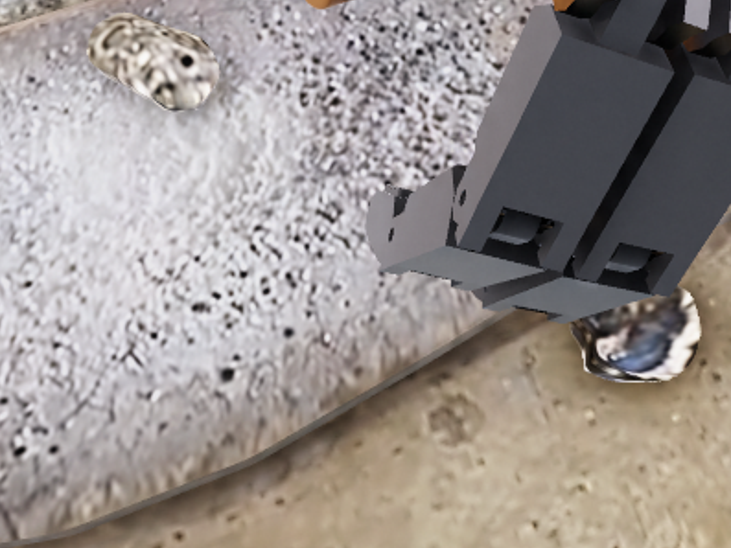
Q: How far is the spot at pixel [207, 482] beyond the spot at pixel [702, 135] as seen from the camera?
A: 183 millimeters.
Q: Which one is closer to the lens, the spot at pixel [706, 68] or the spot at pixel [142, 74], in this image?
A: The spot at pixel [706, 68].
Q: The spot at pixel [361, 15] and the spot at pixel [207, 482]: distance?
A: 177 millimeters.
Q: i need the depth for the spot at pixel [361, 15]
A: 448 millimeters.
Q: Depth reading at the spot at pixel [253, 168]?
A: 435 millimeters.
